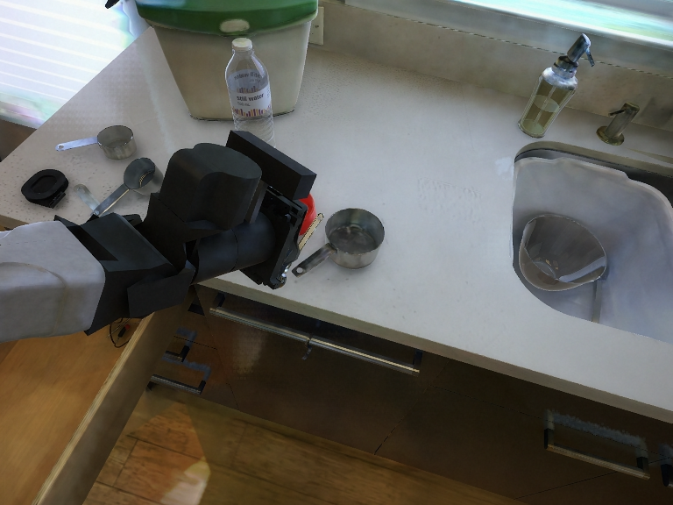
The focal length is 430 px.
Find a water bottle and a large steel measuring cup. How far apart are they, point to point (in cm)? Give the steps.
Water bottle: at (246, 79), depth ≈ 62.4 cm
Large steel measuring cup: at (346, 227), depth ≈ 68.0 cm
Difference across the image ≈ 25.6 cm
Depth difference = 68.0 - 62.4 = 5.6 cm
Total distance = √(difference across the image² + depth difference²) = √(25.6² + 5.6²) = 26.2 cm
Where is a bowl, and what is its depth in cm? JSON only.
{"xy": [545, 234], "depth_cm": 93.4}
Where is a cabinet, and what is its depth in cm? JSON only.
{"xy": [482, 437], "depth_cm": 88.5}
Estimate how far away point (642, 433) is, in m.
0.668
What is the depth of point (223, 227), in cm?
35.4
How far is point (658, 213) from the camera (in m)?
0.826
